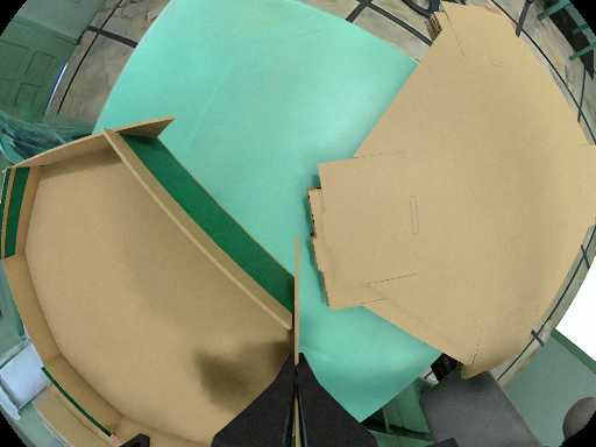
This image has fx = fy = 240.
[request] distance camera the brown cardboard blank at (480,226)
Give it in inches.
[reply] about 8.1 in
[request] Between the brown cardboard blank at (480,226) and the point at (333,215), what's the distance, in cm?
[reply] about 16.2 cm
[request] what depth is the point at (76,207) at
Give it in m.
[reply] about 0.131 m
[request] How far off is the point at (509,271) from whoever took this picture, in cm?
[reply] about 21.2 cm
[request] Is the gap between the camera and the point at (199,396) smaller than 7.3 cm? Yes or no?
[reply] no
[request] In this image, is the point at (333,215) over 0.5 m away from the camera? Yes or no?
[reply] no
